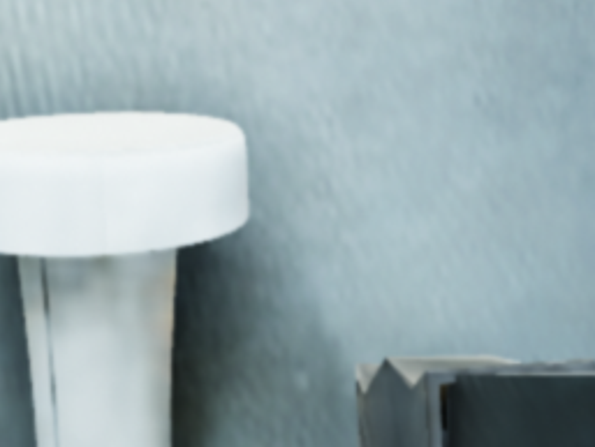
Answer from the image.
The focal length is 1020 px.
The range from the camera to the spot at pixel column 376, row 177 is 5.1in.
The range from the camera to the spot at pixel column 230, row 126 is 4.2in.
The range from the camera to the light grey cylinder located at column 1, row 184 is 3.6in.
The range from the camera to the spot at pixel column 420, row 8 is 5.1in.
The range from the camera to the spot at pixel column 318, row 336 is 5.0in.
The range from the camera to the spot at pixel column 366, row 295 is 5.1in.
